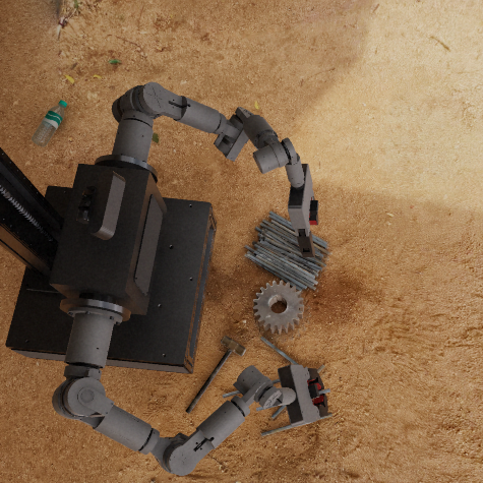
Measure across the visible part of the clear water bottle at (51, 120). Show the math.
Physical size ≈ 20.0 cm
Endpoints: (36, 144), (64, 101)
Size in the image = √((64 - 36)² + (144 - 101)²) = 51 px
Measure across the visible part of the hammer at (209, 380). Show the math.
Physical size ≈ 28.6 cm
Endpoints: (188, 413), (236, 341)
Size in the image = √((236 - 188)² + (413 - 341)²) = 87 px
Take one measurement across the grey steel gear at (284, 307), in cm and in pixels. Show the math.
Physical size ≈ 18.1 cm
Endpoints: (252, 307), (304, 307)
Size in the image = 304 - 252 = 52 px
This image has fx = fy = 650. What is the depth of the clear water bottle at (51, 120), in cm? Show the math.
Depth = focal length × physical size / size in the image = 650 × 20.0 / 51 = 254.9 cm
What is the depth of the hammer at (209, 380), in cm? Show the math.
Depth = focal length × physical size / size in the image = 650 × 28.6 / 87 = 213.7 cm
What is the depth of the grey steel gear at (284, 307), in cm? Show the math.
Depth = focal length × physical size / size in the image = 650 × 18.1 / 52 = 226.3 cm
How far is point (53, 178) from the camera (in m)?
2.464
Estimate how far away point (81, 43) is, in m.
2.691
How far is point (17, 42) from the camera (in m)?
2.678
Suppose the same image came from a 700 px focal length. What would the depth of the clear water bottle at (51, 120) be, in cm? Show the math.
Depth = focal length × physical size / size in the image = 700 × 20.0 / 51 = 274.5 cm
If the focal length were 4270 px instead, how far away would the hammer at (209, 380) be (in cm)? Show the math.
Depth = focal length × physical size / size in the image = 4270 × 28.6 / 87 = 1403.7 cm
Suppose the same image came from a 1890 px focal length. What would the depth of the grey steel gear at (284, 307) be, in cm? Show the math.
Depth = focal length × physical size / size in the image = 1890 × 18.1 / 52 = 657.9 cm
